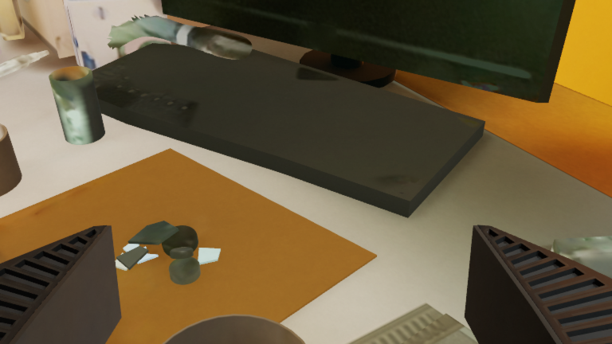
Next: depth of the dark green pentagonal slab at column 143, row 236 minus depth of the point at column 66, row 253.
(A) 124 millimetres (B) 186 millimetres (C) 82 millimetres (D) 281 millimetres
(D) 281 millimetres
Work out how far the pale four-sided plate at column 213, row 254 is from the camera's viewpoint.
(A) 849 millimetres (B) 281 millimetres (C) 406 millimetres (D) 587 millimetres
(C) 406 millimetres
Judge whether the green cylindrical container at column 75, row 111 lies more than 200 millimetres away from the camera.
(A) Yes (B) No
(A) Yes
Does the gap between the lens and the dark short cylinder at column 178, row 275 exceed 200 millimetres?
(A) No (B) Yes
(B) Yes
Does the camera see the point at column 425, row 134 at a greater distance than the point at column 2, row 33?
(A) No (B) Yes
(A) No
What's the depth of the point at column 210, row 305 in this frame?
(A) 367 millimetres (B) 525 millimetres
(A) 367 millimetres
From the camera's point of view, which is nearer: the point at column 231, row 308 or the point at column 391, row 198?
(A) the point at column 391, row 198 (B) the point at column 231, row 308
(B) the point at column 231, row 308
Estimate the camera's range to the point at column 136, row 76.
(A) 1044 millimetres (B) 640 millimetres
(B) 640 millimetres
